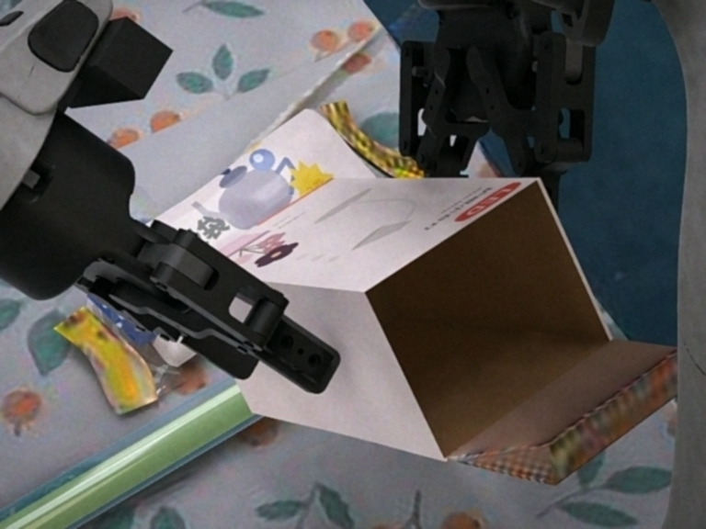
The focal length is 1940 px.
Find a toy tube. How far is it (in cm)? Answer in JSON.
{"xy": [97, 495], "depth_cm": 103.2}
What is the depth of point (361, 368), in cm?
85.4
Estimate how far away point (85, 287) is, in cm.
90.9
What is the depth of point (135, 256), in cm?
82.5
